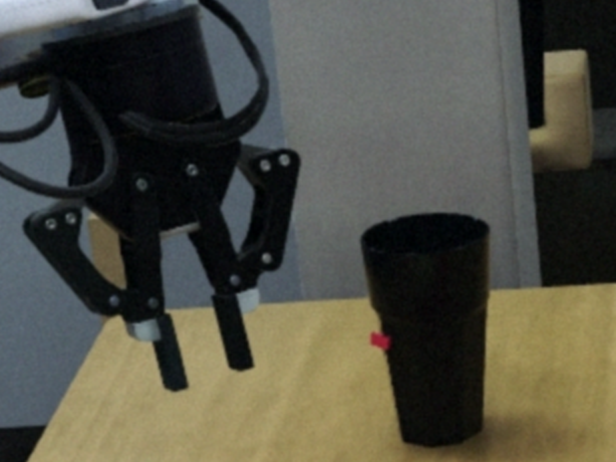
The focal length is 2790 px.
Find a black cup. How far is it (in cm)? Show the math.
Pixel: (408, 272)
Edge pixels: (425, 213), (425, 447)
Span in pixels = 447 − 213 = 234 px
Real span ≈ 14.3 cm
Depth = focal length × real span / span in pixels = 2790 × 14.3 / 234 = 170.5 cm
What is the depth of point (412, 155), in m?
1.96
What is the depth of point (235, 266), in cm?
133.8
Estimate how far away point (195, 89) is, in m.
1.30
